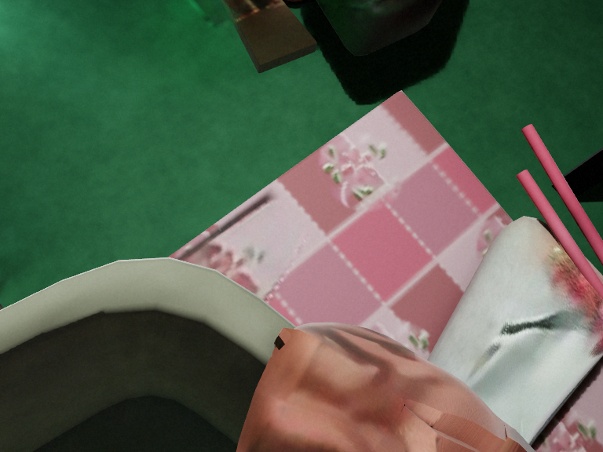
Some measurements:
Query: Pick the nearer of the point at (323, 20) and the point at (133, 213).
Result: the point at (133, 213)
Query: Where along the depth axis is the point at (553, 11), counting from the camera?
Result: approx. 1.63 m
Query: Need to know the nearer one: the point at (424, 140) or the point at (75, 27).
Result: the point at (424, 140)
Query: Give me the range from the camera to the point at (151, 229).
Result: approx. 1.25 m
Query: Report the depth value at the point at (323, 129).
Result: approx. 1.39 m
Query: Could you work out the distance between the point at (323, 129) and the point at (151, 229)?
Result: approx. 0.49 m
